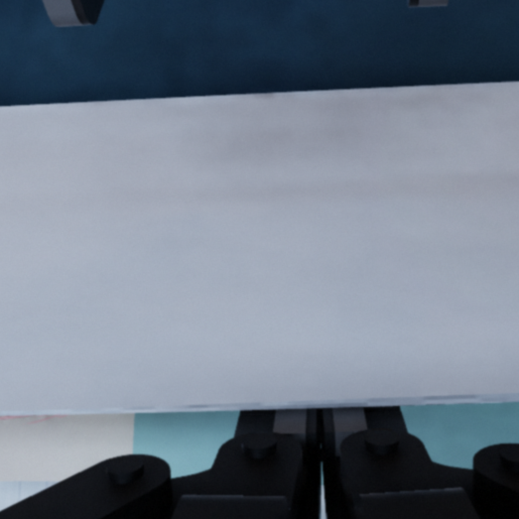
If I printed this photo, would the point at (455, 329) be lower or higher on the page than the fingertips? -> higher
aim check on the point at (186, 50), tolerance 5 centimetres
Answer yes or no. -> no
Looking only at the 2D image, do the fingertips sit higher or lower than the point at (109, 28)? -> lower
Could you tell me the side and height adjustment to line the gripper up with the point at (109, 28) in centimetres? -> 7.3 left / 8.0 up
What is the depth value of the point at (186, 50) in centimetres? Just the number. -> 27.8
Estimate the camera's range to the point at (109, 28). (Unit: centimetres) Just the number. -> 28.2
